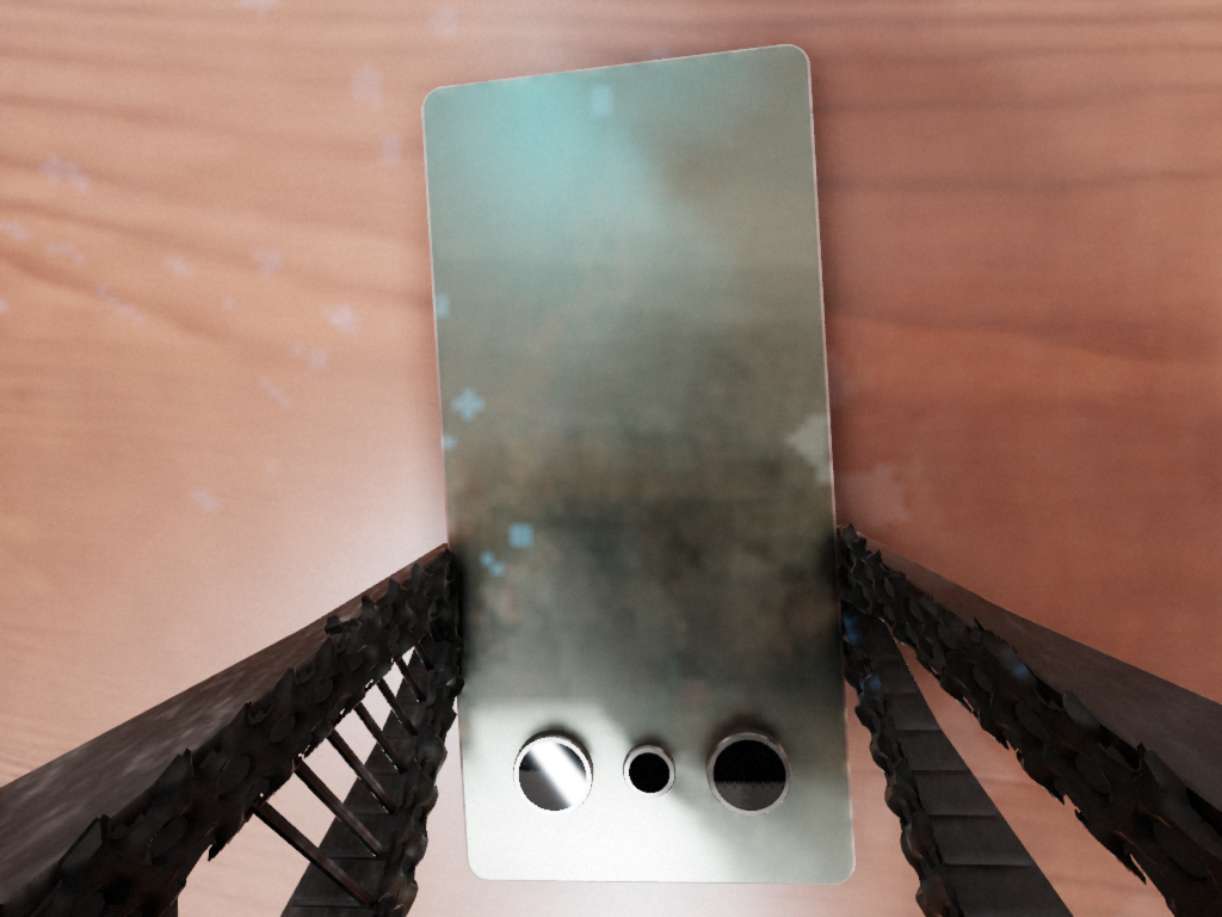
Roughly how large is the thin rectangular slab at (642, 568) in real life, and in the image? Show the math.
Physical span ≈ 16.2 cm
Edges: (614, 65), (660, 882)
Span in the image = √((660 − 614)² + (882 − 65)²) = 818 px
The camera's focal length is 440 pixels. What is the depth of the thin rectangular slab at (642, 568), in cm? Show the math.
Depth = focal length × physical span ÷ span in the image = 440 × 16.2 ÷ 818 = 8.7 cm
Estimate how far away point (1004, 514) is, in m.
0.099
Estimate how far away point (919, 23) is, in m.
0.097
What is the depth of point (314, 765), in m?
0.116
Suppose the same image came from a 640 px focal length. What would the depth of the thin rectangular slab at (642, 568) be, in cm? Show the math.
Depth = focal length × physical span ÷ span in the image = 640 × 16.2 ÷ 818 = 12.7 cm
